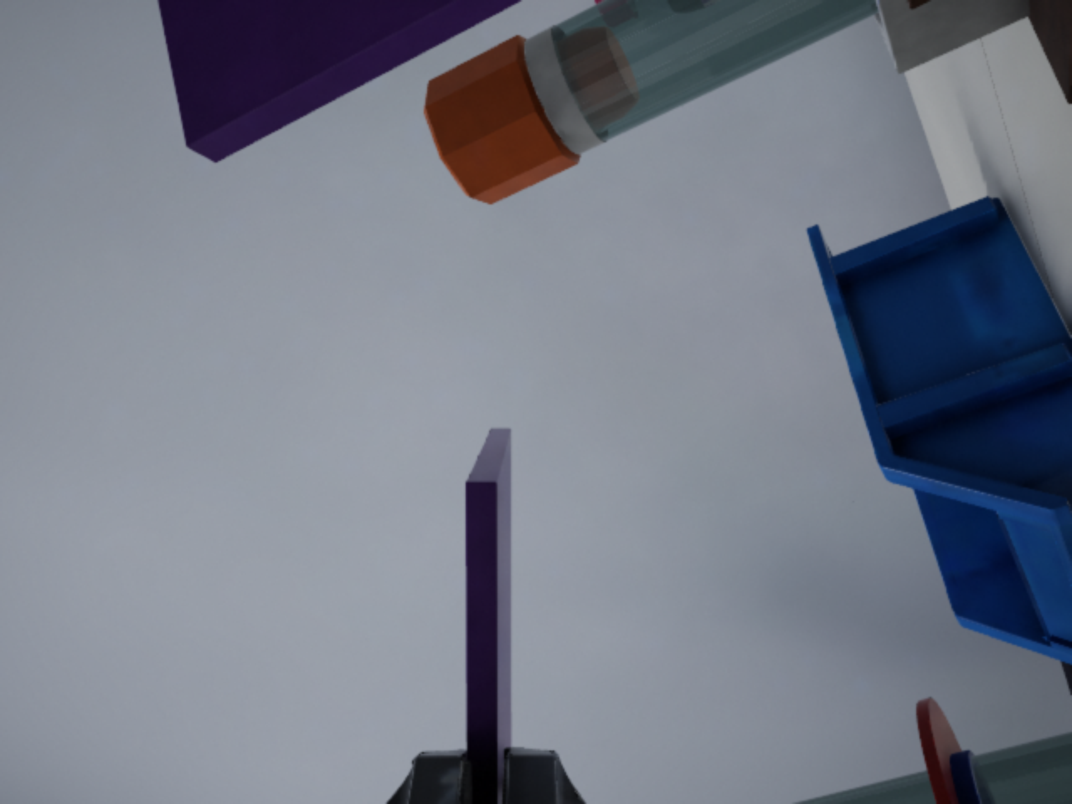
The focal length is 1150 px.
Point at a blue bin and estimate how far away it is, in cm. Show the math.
Pixel: (908, 339)
Opposite edges: (920, 223), (1054, 658)
Apparent span = sqrt((1054 - 920)**2 + (658 - 223)**2) = 455 px
Physical span ~ 18.1 cm
Distance from the camera = focal length * physical span / apparent span = 1150 * 18.1 / 455 = 45.7 cm
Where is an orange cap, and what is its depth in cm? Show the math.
Pixel: (483, 139)
Opposite edges: (465, 62), (525, 188)
Apparent span = sqrt((525 - 465)**2 + (188 - 62)**2) = 140 px
Physical span ~ 2.7 cm
Distance from the camera = focal length * physical span / apparent span = 1150 * 2.7 / 140 = 22.2 cm
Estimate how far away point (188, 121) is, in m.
0.12
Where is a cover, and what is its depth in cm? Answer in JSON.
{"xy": [483, 526], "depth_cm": 18.1}
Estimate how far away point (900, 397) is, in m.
0.42
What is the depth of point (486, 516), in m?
0.18
